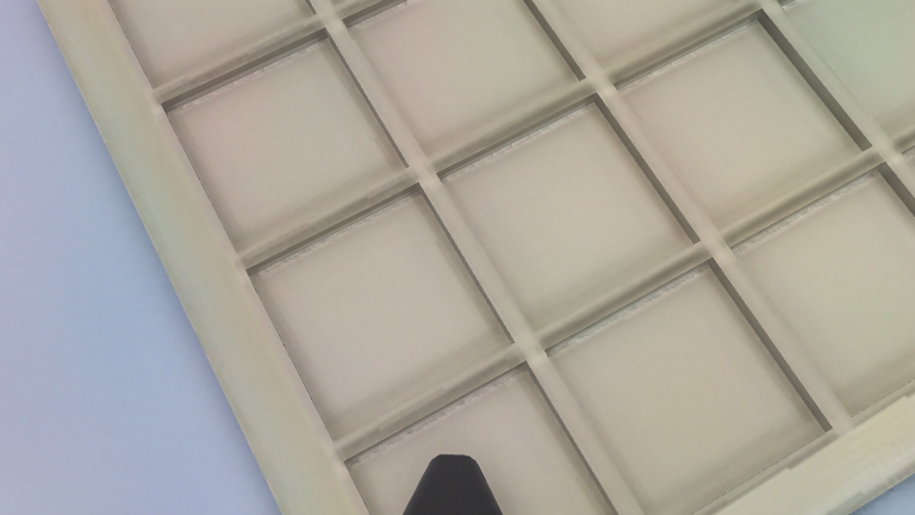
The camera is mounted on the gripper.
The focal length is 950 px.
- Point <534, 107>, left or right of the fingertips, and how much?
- 1.1 centimeters right
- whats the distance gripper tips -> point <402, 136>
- 5.2 centimeters
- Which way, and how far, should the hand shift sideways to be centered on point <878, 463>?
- 5.3 centimeters right
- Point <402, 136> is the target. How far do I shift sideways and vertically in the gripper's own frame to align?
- 0.8 centimeters left / 2.5 centimeters up
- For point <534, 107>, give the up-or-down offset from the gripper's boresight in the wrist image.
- 2.8 centimeters up
